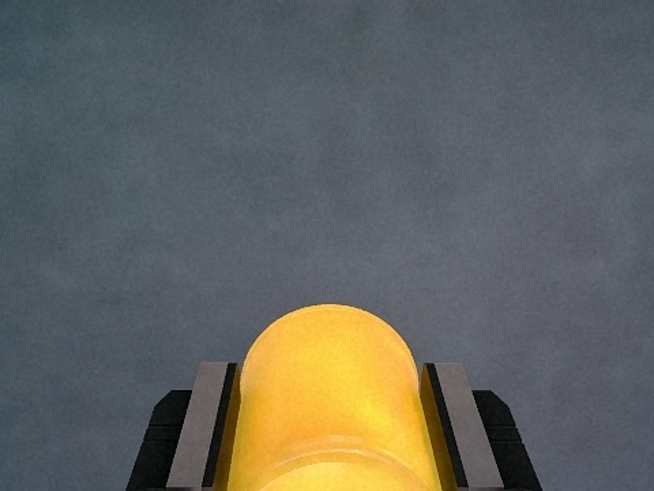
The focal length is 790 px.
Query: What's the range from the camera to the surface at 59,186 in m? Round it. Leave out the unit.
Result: 0.26
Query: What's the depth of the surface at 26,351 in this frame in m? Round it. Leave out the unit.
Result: 0.26
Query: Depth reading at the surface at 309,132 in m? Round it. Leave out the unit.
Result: 0.26
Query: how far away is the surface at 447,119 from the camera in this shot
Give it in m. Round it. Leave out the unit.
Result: 0.27
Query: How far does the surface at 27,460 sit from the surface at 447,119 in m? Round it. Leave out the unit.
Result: 0.19
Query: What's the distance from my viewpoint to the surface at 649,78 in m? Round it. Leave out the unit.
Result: 0.27
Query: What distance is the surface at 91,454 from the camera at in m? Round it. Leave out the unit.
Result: 0.27
